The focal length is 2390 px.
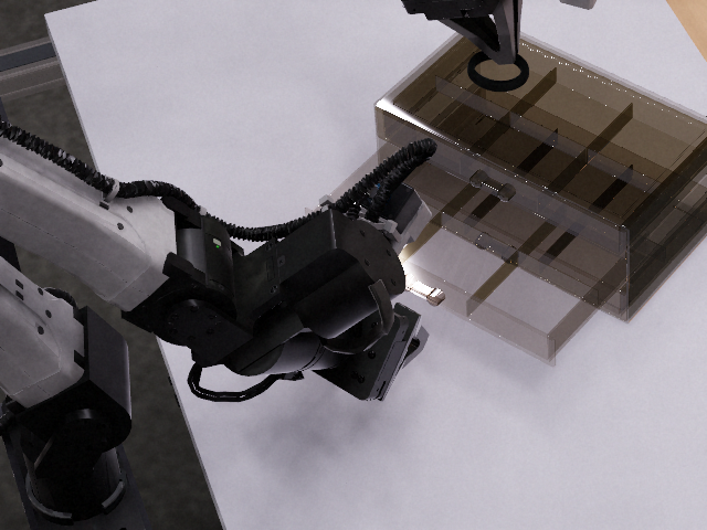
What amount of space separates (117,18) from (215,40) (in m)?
0.094

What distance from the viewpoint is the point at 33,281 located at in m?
2.733

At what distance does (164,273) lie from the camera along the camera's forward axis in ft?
4.883

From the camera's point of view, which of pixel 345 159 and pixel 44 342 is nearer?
pixel 44 342

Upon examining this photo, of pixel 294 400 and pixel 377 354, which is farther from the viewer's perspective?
pixel 294 400

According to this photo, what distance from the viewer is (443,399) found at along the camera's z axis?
1.743m

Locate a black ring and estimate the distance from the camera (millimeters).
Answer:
[497,85], 1793 millimeters

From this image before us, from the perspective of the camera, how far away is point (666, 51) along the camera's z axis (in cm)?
198.1

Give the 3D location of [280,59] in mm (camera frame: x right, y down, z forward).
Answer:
(-62, -173, 2010)

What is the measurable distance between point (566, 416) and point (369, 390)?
16.6 cm

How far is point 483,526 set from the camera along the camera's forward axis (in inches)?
65.45

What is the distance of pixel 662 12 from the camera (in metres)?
2.015

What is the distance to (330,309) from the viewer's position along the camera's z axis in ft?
5.044

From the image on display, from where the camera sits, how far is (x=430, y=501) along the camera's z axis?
1.680 meters

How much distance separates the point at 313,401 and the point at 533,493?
0.182 meters

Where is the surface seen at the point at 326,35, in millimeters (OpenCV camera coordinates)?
(-23, -194, 2026)

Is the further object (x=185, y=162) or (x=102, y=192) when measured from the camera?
(x=185, y=162)

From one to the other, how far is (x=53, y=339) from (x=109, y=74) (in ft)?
1.674
